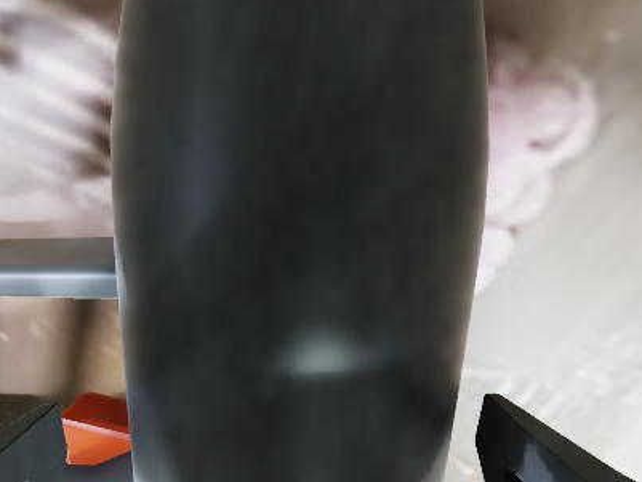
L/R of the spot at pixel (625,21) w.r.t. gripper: Right
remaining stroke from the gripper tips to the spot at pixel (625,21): 33 millimetres
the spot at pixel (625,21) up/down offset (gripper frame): Up: 78 millimetres
